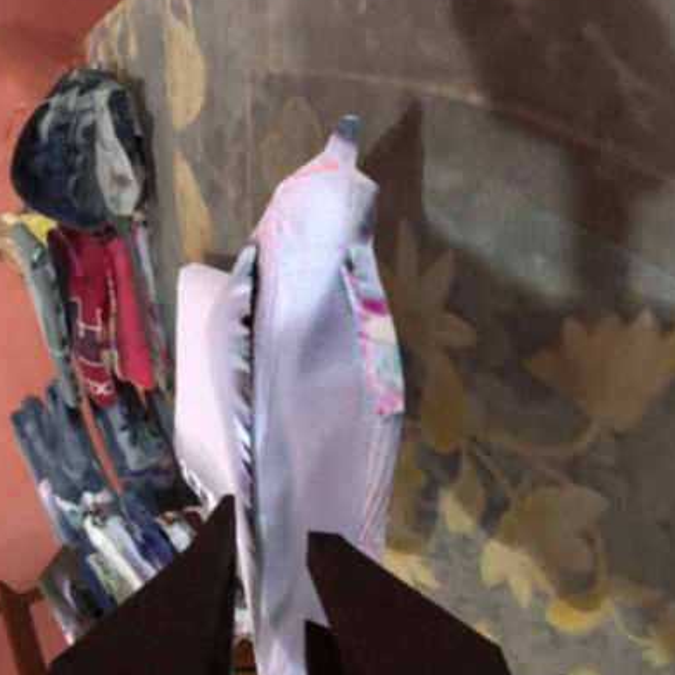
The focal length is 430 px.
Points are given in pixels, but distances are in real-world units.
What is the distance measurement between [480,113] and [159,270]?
0.379 m

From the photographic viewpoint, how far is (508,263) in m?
0.102

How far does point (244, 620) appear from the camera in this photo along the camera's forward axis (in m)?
0.303

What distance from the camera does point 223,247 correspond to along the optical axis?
24.9 cm

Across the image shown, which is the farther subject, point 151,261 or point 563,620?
point 151,261

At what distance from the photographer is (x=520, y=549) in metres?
0.114

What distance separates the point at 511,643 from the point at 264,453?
0.121 metres

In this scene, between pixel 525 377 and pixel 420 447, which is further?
pixel 420 447

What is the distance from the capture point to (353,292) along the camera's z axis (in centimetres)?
7.9

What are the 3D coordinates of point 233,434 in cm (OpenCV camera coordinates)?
(-2.7, 2.5, 10.7)

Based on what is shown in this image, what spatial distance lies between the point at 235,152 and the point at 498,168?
148 millimetres

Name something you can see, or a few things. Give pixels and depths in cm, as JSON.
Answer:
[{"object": "folded grey shirt", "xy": [54, 316], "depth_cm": 34.6}, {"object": "folded dark red shirt", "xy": [92, 254], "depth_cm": 34.4}, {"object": "folded clothes", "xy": [144, 358], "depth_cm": 40.9}]

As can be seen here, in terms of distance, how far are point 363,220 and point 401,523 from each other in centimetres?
13.5

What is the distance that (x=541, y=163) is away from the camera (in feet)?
0.281

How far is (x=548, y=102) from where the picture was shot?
7.9 cm

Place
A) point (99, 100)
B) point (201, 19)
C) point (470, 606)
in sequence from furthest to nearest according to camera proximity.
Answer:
point (99, 100) → point (201, 19) → point (470, 606)

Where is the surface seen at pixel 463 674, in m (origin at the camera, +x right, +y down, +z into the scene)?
(0.018, 0.039, 0.039)

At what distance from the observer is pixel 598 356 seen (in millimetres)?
86
